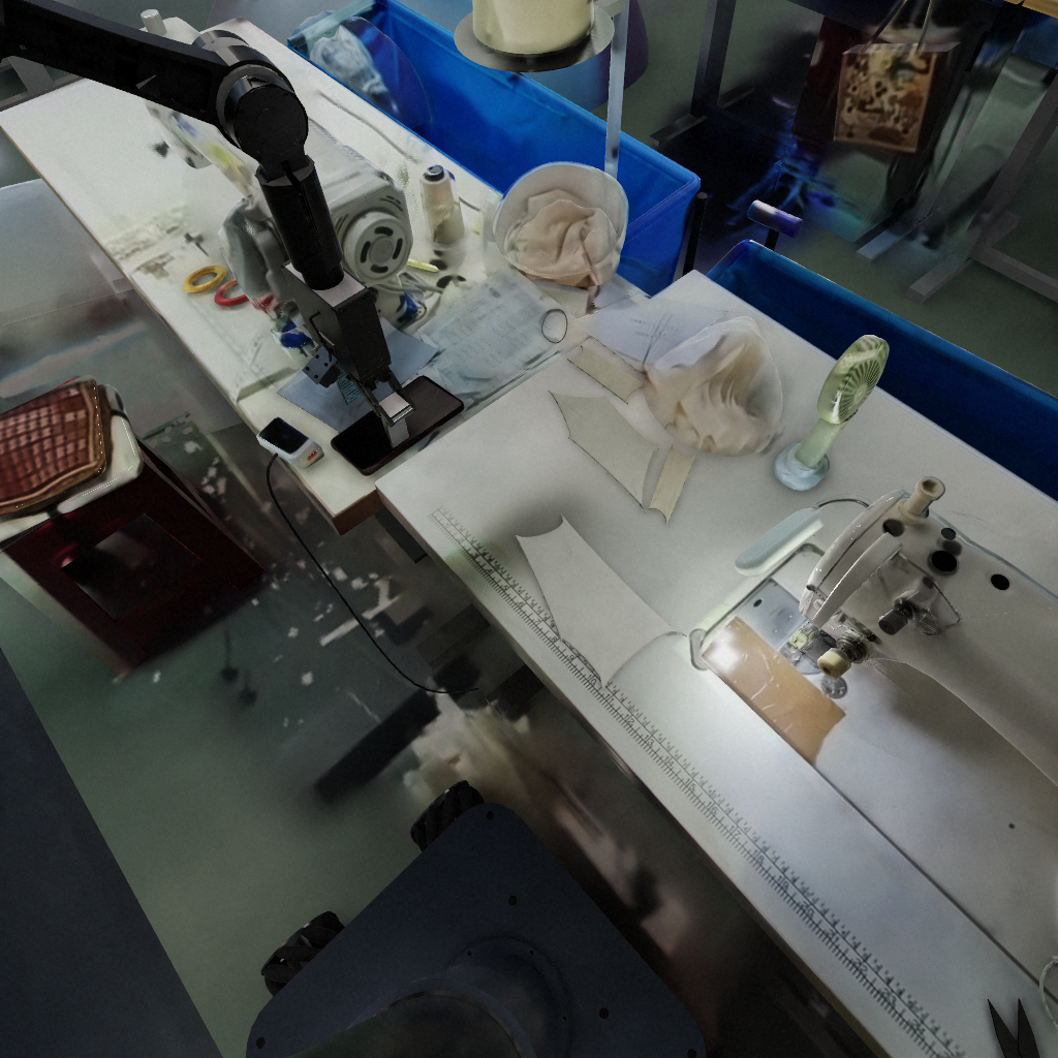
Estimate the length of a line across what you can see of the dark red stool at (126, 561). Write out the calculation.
True size ≈ 38.5 cm
Endpoints: (53, 622), (202, 499)
Size in pixels = sqrt((202 - 53)^2 + (622 - 499)^2) = 193 px
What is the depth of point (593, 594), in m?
0.691
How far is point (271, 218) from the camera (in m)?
0.758
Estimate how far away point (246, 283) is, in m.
0.808
